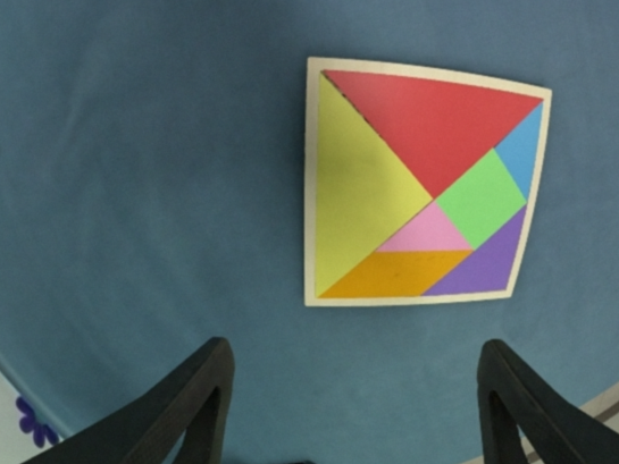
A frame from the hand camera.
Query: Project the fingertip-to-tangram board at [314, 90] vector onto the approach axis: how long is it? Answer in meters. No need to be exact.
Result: I'd say 0.10 m.
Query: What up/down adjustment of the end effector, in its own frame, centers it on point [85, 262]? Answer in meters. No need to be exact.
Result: The up/down offset of point [85, 262] from the tool axis, in the end effector's frame, is 0.03 m down.
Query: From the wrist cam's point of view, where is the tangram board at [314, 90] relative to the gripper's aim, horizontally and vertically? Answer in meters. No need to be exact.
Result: Approximately 0.02 m left and 0.06 m up.
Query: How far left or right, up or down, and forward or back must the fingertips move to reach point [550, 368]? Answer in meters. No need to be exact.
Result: Move 0.18 m right, 0.17 m down and 0.09 m forward.
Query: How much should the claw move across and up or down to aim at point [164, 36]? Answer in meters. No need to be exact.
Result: About 0.10 m left and 0.09 m up.
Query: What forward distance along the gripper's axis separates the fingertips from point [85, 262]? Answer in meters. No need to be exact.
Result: Looks like 0.07 m.
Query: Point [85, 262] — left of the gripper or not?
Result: Yes
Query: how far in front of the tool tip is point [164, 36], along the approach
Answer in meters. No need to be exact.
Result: 0.10 m more.
